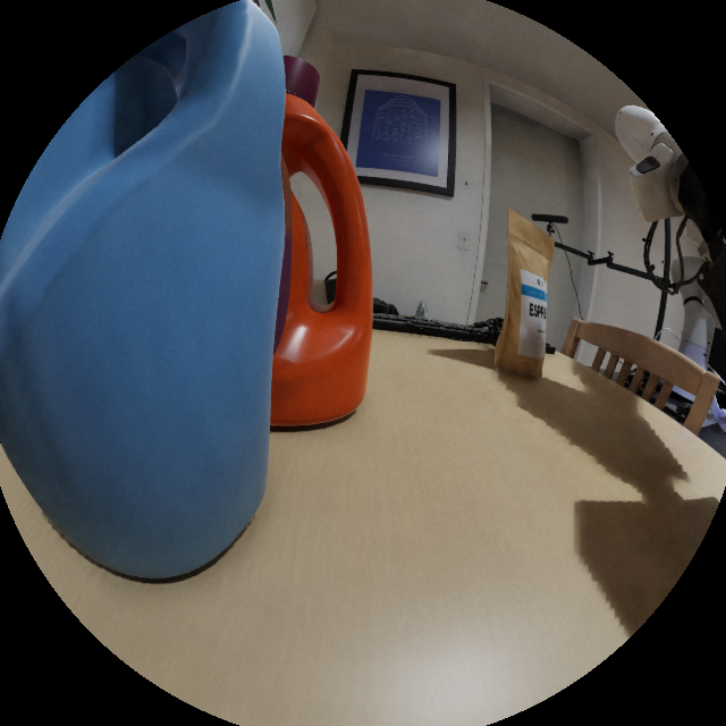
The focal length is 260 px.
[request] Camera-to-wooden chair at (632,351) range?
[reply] Depth: 36.9 centimetres.
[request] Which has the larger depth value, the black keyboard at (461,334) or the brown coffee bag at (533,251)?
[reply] I think the black keyboard.
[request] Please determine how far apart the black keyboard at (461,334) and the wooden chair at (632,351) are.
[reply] It's about 42.9 centimetres.
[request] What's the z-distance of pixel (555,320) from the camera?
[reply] The camera is 157.8 centimetres from pixel (555,320).
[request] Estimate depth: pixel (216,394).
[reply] Approximately 4.9 centimetres.
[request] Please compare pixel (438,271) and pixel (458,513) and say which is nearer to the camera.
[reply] It's pixel (458,513).
